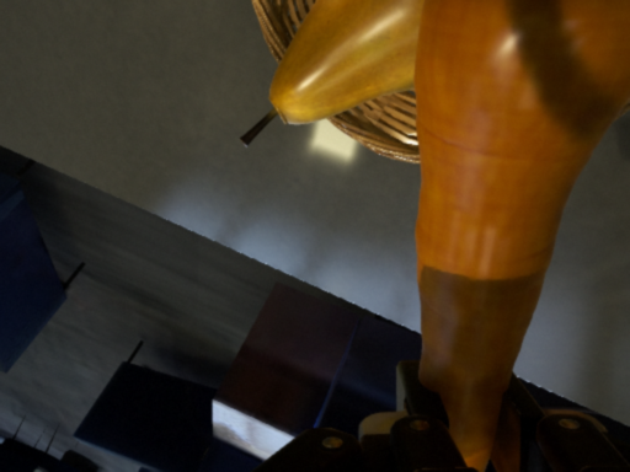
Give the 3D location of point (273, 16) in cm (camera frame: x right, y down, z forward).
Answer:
(-1.6, -8.7, 23.4)

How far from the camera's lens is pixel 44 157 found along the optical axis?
49.3cm

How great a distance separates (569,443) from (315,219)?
0.313 metres

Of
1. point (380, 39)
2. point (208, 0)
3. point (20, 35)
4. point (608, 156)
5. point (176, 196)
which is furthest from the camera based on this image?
point (176, 196)

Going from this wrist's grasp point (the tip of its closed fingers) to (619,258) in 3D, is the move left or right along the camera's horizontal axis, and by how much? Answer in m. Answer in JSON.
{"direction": "right", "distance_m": 0.136}

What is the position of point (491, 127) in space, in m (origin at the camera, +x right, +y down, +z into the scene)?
(0.028, -0.017, 0.095)

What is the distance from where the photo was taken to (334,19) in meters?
0.215

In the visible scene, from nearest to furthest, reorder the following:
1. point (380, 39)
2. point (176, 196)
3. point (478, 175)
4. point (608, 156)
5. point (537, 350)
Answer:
1. point (478, 175)
2. point (380, 39)
3. point (608, 156)
4. point (537, 350)
5. point (176, 196)

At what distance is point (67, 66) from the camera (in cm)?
39.7

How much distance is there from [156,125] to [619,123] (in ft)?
0.929

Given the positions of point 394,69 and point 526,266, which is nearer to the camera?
point 526,266

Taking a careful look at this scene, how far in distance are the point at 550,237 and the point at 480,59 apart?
0.143ft

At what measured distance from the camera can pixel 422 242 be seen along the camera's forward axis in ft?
0.406

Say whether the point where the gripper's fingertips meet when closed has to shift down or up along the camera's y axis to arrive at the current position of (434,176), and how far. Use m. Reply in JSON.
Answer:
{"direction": "up", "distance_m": 0.055}

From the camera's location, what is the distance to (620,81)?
89 millimetres

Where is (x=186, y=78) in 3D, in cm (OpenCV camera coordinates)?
(-7.9, -9.7, 36.3)

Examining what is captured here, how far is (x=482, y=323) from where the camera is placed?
12.3cm

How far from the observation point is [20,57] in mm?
409

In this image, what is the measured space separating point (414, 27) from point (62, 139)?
1.139ft

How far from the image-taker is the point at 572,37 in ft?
0.271

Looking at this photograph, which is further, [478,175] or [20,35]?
[20,35]

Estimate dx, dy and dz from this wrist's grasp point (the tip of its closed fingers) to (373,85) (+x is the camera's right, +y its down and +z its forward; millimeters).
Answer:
(-15, -100, 59)

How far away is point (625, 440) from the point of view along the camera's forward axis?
113.6cm

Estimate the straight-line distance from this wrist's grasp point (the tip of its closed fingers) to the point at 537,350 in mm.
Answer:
295

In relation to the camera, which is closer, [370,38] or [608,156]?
[370,38]

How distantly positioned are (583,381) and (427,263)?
0.371m
